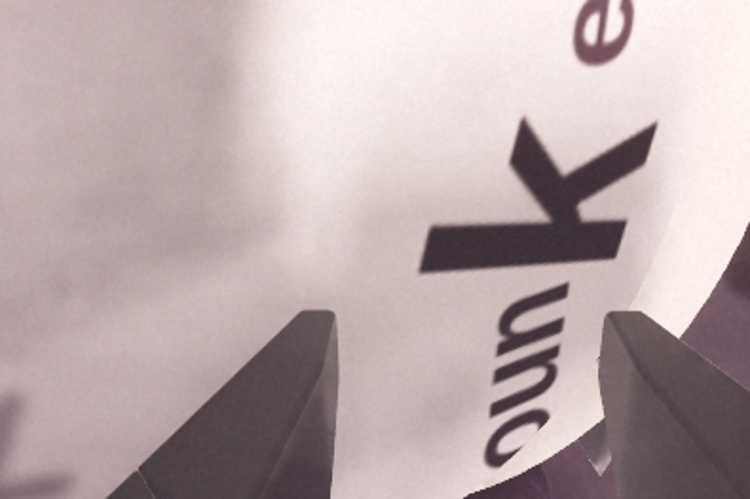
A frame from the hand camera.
pixel x=395, y=283 ahead of fingertips along the gripper's pointing direction	2.9 cm
